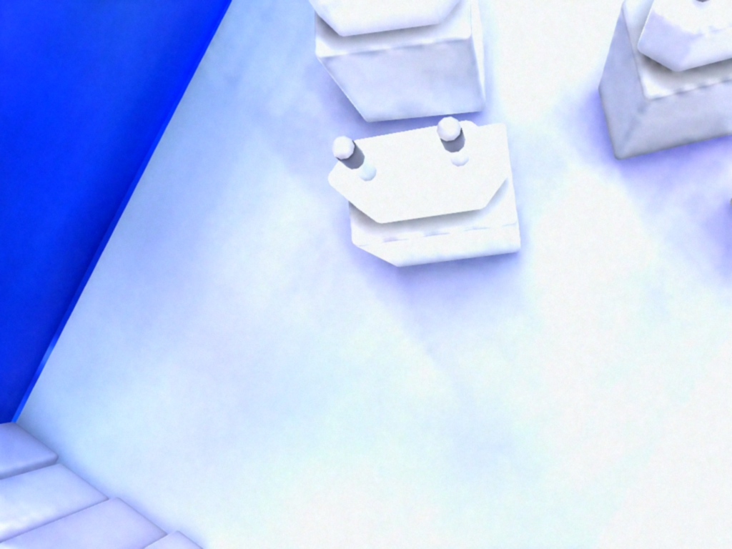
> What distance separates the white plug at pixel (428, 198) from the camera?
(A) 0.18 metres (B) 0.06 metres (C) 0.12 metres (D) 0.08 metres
(C)
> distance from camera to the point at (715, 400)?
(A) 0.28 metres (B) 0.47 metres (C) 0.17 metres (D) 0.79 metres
(C)
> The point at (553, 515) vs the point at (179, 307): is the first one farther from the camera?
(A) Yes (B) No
(B)
